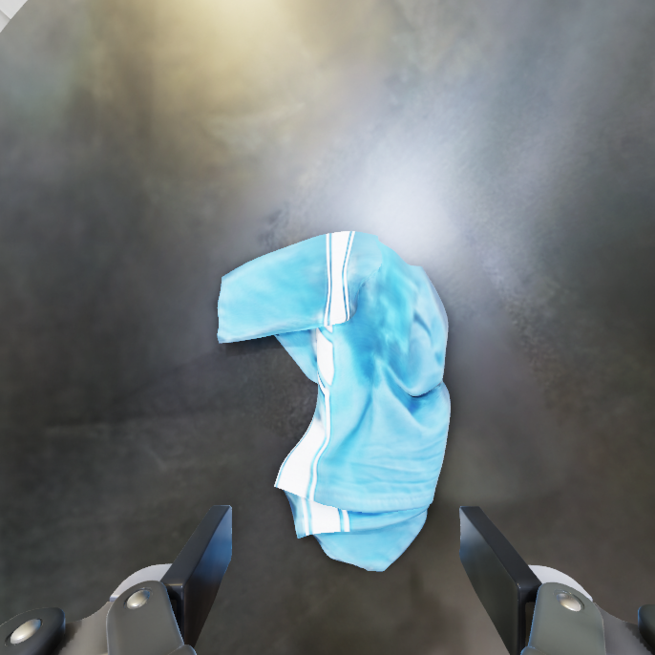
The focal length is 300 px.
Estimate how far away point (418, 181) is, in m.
0.304
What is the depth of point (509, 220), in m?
0.288
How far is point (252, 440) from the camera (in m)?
0.299
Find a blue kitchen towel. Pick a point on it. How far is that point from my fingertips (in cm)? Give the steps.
Where the fingertips would meet: pixel (346, 510), depth ≈ 12.6 cm
Blue kitchen towel: pixel (372, 489), depth ≈ 25.1 cm
Ahead = object depth - fingertip depth = 25.1 - 12.6 = 12.5 cm
Right of the fingertips ≈ 2.7 cm
Down from the fingertips ≈ 5.9 cm
Total distance = sqrt(ahead^2 + right^2 + down^2) = sqrt(12.5^2 + 2.7^2 + 5.9^2) = 14.1 cm
